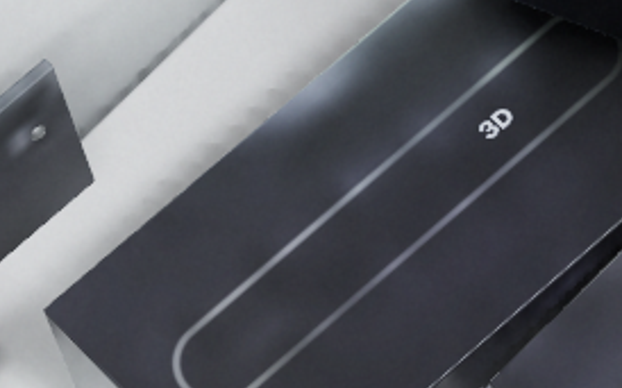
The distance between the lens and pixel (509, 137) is 1.4 m.
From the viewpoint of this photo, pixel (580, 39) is 1.4 m away.
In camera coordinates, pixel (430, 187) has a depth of 1.4 m.
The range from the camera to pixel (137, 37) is 1.5 m.
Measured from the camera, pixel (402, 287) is 1.3 m away.
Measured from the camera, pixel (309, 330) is 1.3 m away.
